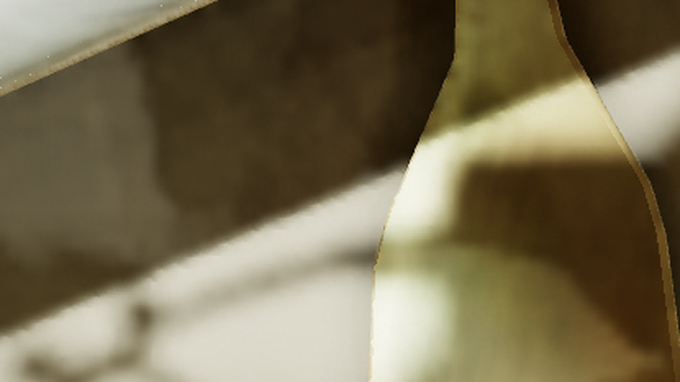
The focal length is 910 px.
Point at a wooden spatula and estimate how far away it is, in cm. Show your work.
Location: (551, 363)
Opposite edges: (380, 238), (663, 228)
Size in the image = sqrt((663 - 380)**2 + (238 - 228)**2) = 283 px
True size ~ 5.7 cm
Depth = focal length * true size / size in the image = 910 * 5.7 / 283 = 18.3 cm
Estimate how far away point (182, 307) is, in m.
0.209
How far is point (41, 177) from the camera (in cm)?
22.7
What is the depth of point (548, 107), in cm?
18.9
